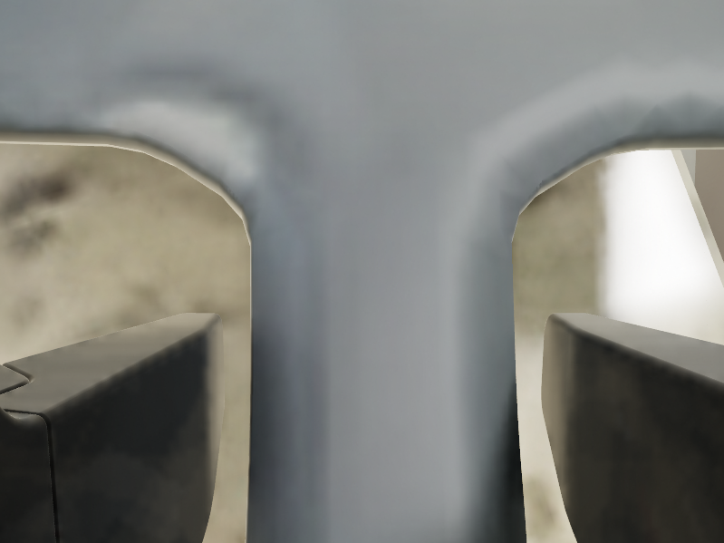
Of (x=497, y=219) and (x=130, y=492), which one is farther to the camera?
(x=497, y=219)

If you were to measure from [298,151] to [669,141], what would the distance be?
4.1 centimetres

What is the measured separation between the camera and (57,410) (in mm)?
65

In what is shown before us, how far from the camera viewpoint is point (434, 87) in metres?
0.116

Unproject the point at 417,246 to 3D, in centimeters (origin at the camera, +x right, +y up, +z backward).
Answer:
(0.6, 0.3, -11.1)

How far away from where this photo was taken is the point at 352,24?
11.8 centimetres

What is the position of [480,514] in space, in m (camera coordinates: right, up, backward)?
(0.011, -0.023, -0.103)

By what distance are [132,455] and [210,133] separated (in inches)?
1.74

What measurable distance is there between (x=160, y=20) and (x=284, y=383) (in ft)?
0.136

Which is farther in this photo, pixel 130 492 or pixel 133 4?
pixel 133 4

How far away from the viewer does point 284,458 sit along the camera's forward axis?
0.104 m

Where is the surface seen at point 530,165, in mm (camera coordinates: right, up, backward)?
(18, 11, -115)

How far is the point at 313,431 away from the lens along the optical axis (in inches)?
4.11

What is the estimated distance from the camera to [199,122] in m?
0.114

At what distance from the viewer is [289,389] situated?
10.6 cm

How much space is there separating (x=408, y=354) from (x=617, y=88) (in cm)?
3.7

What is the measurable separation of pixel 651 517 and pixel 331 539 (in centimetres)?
3.1

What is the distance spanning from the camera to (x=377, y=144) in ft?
0.373

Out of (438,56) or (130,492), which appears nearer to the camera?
(130,492)

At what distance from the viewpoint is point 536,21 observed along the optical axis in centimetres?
11.9
